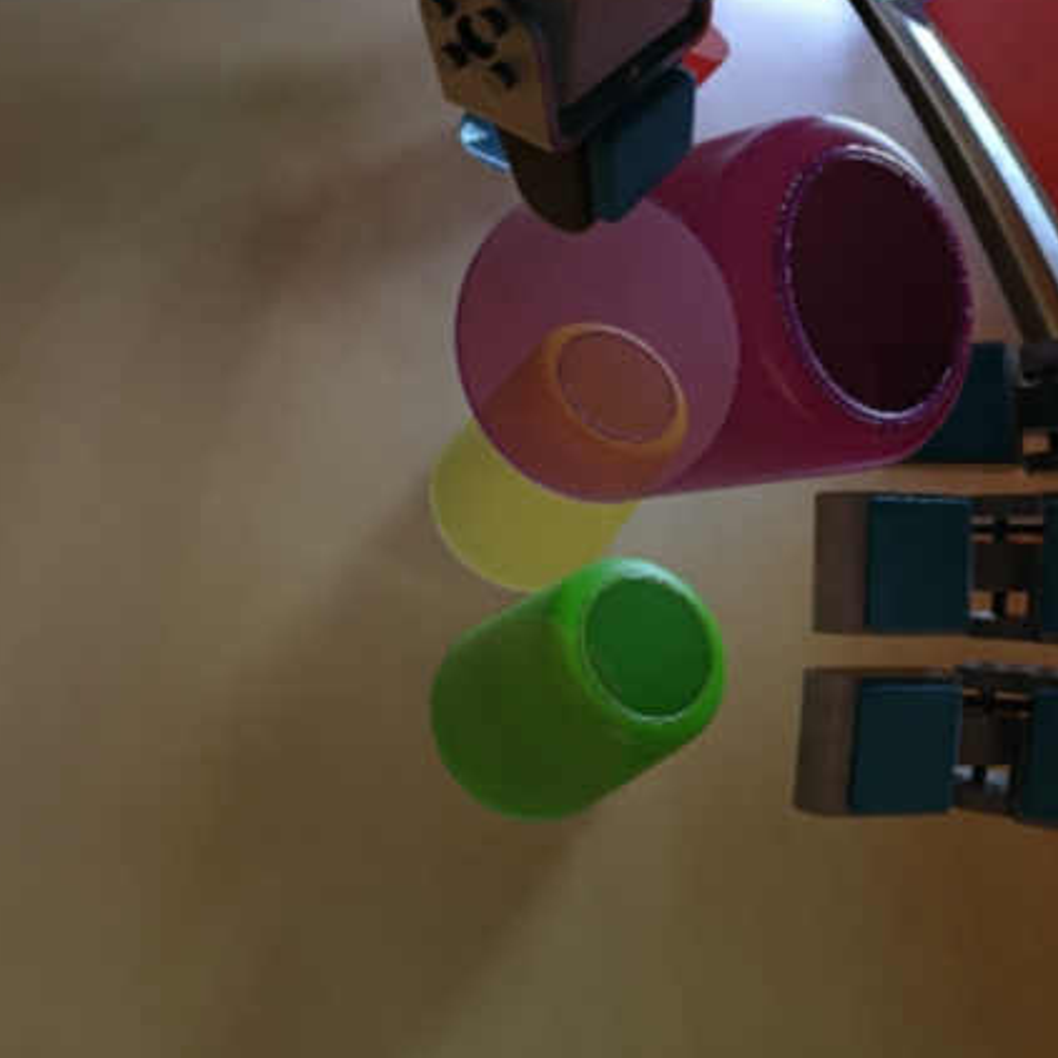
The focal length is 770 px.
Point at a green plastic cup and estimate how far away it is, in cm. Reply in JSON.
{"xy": [587, 685], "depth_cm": 19.4}
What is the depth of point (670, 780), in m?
0.289
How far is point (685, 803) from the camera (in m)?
0.288
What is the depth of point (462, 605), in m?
0.278
